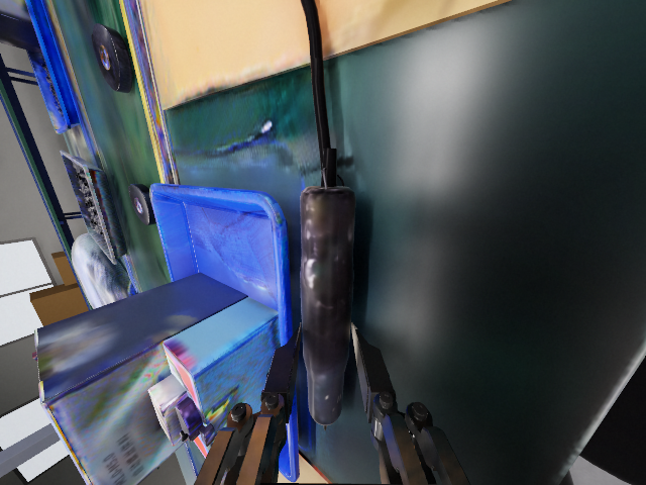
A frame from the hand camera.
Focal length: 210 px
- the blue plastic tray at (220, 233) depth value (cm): 25.1
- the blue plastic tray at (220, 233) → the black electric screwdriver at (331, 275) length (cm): 18.5
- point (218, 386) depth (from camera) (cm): 17.0
